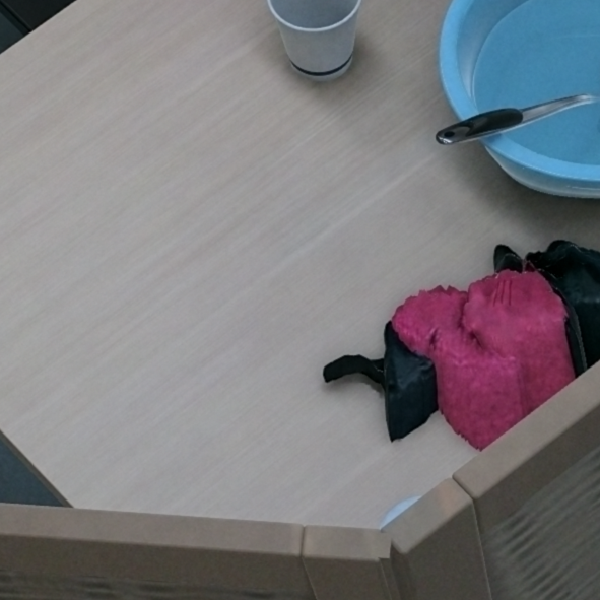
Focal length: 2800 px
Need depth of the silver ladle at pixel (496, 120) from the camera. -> 220 centimetres.
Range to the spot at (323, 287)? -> 226 centimetres.
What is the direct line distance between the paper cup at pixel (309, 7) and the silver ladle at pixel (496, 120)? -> 25 centimetres.
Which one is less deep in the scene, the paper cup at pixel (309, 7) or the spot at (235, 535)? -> The spot at (235, 535).
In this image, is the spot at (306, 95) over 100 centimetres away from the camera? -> Yes.
